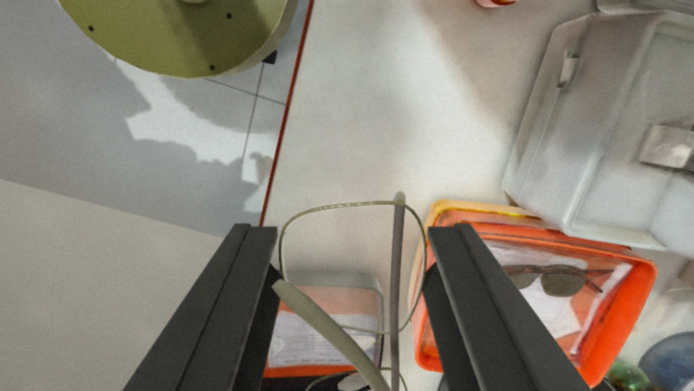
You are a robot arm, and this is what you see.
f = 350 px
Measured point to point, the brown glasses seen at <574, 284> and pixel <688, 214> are 4.9 inches apart.
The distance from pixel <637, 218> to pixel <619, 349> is 6.3 inches.
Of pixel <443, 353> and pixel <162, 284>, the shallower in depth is pixel <443, 353>.
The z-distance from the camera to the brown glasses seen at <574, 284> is 15.4 inches.
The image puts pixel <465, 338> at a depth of 2.6 inches.
